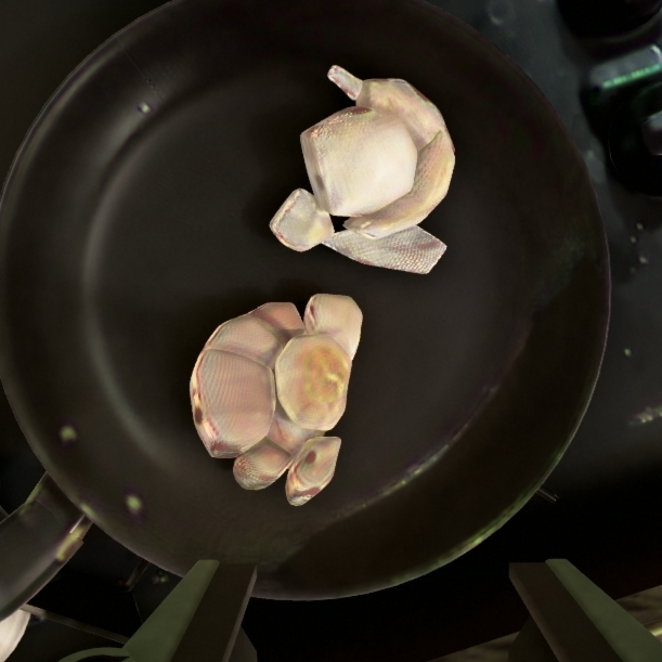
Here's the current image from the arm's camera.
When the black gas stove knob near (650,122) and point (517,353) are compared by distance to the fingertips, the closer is point (517,353).
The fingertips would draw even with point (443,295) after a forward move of 10.0 cm.
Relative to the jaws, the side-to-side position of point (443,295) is 2.5 cm to the right.
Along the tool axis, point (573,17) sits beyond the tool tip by 13.9 cm.
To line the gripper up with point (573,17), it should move 7.9 cm to the right and 17.2 cm up.
